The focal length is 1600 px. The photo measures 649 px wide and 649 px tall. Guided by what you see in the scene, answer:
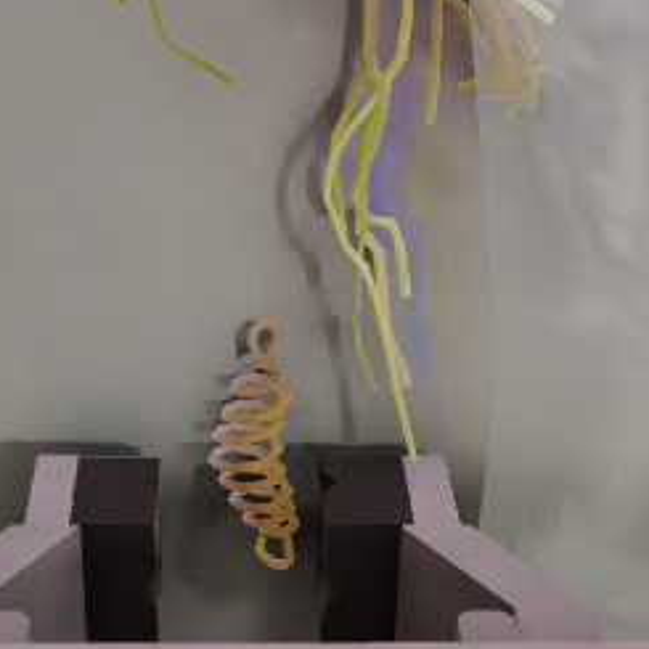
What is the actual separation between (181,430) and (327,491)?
0.022 meters

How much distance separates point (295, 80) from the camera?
0.171 metres

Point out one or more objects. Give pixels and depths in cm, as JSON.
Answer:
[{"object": "orange-tan coil", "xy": [282, 499], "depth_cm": 18.8}, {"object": "white scrap", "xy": [369, 22], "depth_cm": 16.5}]

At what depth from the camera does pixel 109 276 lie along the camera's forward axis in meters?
0.181

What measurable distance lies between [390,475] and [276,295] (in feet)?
0.080

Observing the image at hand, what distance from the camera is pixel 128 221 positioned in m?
0.178

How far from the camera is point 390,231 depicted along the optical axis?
174 mm

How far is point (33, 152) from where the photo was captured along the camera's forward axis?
17.4 centimetres

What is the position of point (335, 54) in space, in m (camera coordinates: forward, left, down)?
(0.170, -0.001, -0.028)

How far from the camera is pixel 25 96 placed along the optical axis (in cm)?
17.1

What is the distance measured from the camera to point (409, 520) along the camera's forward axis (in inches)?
6.84

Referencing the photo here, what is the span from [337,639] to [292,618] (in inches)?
0.96

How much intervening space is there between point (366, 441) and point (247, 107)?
4.4 centimetres

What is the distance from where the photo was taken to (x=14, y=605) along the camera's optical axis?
0.162 metres

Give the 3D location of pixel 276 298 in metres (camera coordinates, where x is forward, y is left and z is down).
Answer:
(0.183, 0.005, -0.003)
